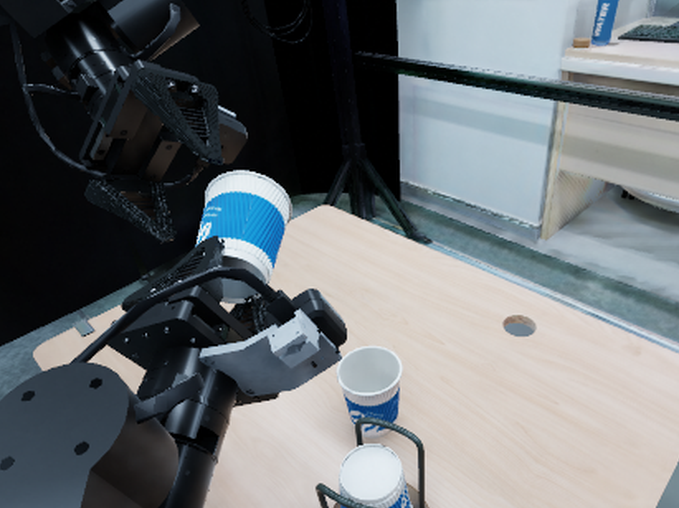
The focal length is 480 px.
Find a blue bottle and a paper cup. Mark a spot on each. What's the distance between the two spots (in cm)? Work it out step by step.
Blue bottle: pixel (607, 5), depth: about 151.4 cm
Paper cup: pixel (235, 198), depth: about 38.3 cm
Difference across the image: about 113.2 cm
Depth difference = 151.4 - 38.3 = 113.1 cm
Total distance = sqrt(difference across the image^2 + depth difference^2) = sqrt(113.2^2 + 113.1^2) = 160.0 cm
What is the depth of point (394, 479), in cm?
42.8
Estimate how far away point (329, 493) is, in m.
0.39
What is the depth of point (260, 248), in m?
0.37
